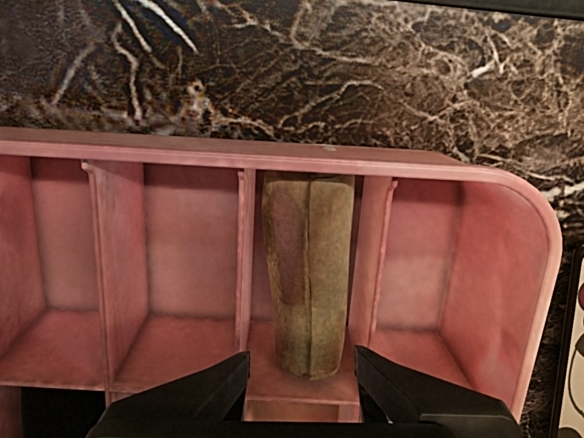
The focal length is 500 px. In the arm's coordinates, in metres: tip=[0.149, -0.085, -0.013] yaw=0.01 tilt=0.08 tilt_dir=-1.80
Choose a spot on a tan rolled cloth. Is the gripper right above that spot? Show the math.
Tan rolled cloth: pixel (308, 286)
Spot straight below the gripper: (301, 294)
Gap right in the picture ≈ 0.003 m
Gap up in the picture ≈ 0.004 m
Picture right, in the arm's axes = (cos(yaw), sin(yaw)) = (cos(0.01), sin(0.01)) = (1.000, 0.010)
Picture up, in the arm's axes = (-sin(yaw), cos(yaw)) = (-0.010, 1.000)
Move = gap right × picture right + gap up × picture up = 0.003 × (1.000, 0.010) + 0.004 × (-0.010, 1.000) = (0.003, 0.004) m
Goal = tip + move = (0.149, -0.085) + (0.003, 0.004) = (0.152, -0.081) m
Length of the move = √(0.003² + 0.004²) = 0.005 m
Lined up (within 0.02 m)? 0.005 < 0.02, so yes
